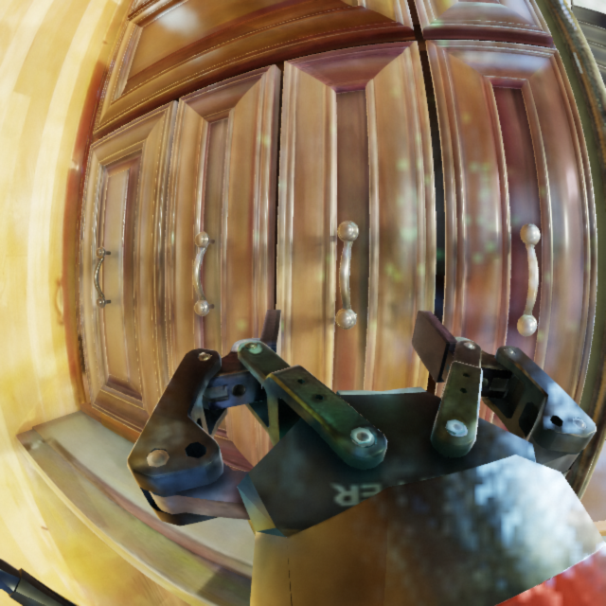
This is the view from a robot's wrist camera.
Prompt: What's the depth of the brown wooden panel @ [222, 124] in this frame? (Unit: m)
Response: approximately 0.338 meters

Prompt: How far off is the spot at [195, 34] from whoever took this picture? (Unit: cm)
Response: approximately 33.8 centimeters

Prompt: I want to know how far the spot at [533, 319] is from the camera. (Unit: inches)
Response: approximately 8.3 inches

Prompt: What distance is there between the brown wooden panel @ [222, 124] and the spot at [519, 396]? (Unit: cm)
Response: approximately 40.0 centimeters

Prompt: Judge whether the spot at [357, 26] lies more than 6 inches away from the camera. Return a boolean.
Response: true

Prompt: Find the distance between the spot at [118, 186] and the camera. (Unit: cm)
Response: approximately 40.9 centimeters

